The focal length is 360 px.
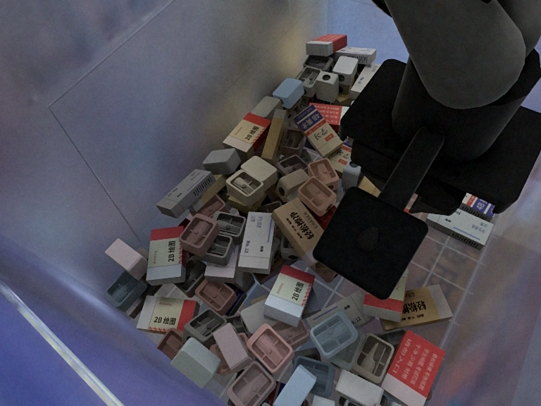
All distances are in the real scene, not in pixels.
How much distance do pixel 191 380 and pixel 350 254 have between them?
0.147m

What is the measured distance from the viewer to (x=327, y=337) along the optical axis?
24.3cm

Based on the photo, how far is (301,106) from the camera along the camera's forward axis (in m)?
0.388

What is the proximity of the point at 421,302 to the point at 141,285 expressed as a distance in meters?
0.223

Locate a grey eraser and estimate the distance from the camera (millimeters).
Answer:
[187,194], 292 millimeters

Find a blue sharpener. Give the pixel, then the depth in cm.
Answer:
(127, 292), 29.4 cm

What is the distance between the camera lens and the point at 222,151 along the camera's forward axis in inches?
12.59

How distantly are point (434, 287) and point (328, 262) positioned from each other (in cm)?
15.0

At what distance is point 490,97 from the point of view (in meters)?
0.148

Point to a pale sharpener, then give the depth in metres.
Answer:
(190,358), 0.235 metres

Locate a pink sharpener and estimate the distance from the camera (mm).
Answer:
(206, 228), 279 mm

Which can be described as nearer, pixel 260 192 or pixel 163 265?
pixel 163 265

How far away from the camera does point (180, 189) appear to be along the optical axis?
0.302 metres

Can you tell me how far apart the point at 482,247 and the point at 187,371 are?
0.820 ft

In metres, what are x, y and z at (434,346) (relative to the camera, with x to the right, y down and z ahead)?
(0.112, 0.098, 0.244)

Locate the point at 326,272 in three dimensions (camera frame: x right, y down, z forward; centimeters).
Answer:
(4.7, 5.8, 30.0)

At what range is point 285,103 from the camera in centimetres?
35.8

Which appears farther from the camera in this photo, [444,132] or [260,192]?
[260,192]

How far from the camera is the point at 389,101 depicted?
0.714ft

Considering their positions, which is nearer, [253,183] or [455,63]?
[455,63]

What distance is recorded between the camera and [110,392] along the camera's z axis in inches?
3.99
